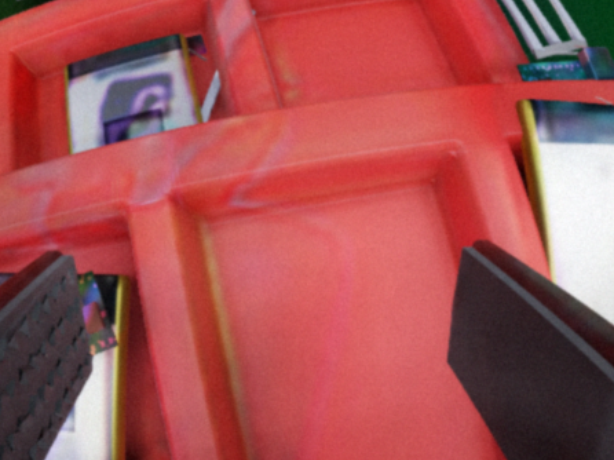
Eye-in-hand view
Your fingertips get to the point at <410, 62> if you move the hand 7 cm to the right, 6 cm up and 14 cm forward.
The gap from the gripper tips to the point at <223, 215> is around 8 cm.
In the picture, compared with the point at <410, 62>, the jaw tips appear lower.
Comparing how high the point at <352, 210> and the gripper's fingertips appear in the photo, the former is higher.
